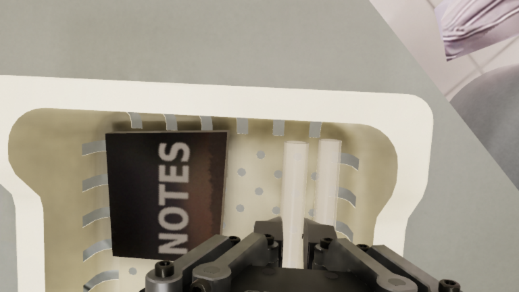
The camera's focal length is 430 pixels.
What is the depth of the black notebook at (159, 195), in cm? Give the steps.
Real size: about 6.8 cm
Edge pixels: (108, 196), (225, 194)
Size in pixels = sqrt((225 - 108)^2 + (196 - 194)^2) = 117 px
Depth = focal length * real size / size in pixels = 430 * 6.8 / 117 = 25.0 cm
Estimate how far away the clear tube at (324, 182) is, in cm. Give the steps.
Real size: about 1.3 cm
Edge pixels: (315, 182), (338, 184)
Size in pixels = sqrt((338 - 315)^2 + (184 - 182)^2) = 23 px
Depth = focal length * real size / size in pixels = 430 * 1.3 / 23 = 24.3 cm
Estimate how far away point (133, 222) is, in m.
0.249
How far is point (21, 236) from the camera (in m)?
0.207
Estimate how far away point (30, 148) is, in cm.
19.2
